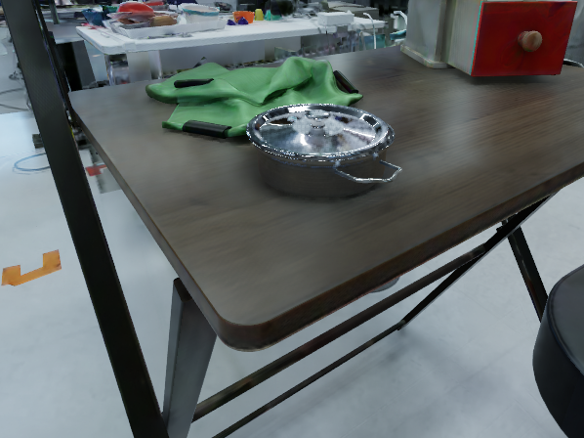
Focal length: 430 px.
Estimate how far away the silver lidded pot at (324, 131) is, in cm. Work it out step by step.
True size ~ 9.6 cm
Endpoints: (246, 131), (388, 131)
Size in pixels = 388 - 246 = 142 px
Depth = focal length * true size / size in pixels = 430 * 9.6 / 142 = 29.1 cm
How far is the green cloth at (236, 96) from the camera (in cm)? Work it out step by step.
True size ~ 19.0 cm
Endpoints: (174, 108), (344, 76)
Size in pixels = sqrt((344 - 174)**2 + (108 - 76)**2) = 173 px
Depth = focal length * true size / size in pixels = 430 * 19.0 / 173 = 47.2 cm
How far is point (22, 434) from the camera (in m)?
0.85
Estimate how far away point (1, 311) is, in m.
1.14
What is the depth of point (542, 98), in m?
0.48
